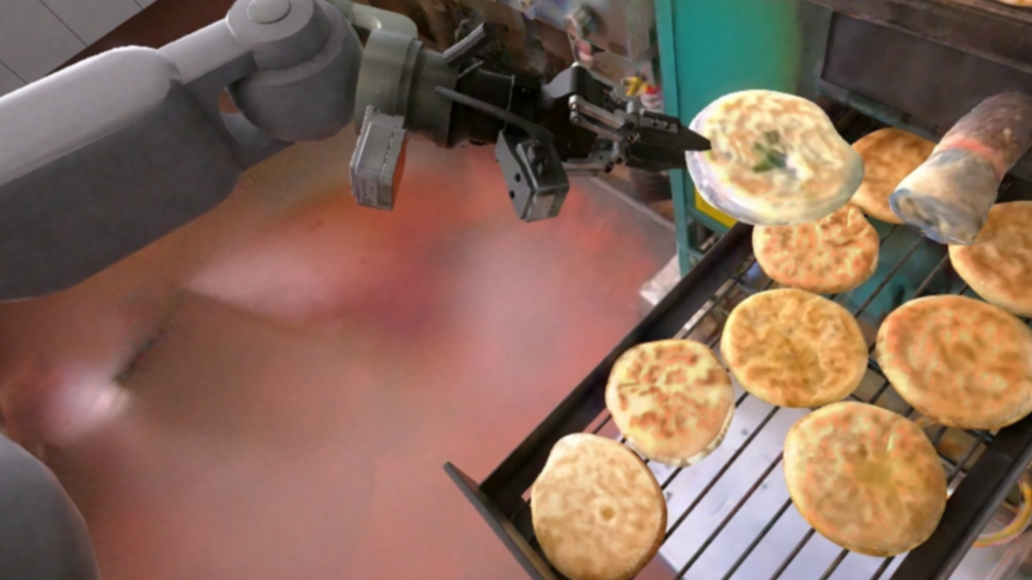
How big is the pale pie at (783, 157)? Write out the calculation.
Actual span ≈ 12.3 cm
Opposite edges: (686, 157), (860, 157)
Apparent span = 860 − 686 = 174 px
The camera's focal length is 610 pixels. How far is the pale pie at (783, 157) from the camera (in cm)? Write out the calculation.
Depth = focal length × actual span ÷ apparent span = 610 × 12.3 ÷ 174 = 43.1 cm
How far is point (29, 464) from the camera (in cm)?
14.3
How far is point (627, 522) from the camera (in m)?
0.515
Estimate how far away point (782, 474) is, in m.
1.144
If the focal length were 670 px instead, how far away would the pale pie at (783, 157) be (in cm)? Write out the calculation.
Depth = focal length × actual span ÷ apparent span = 670 × 12.3 ÷ 174 = 47.4 cm
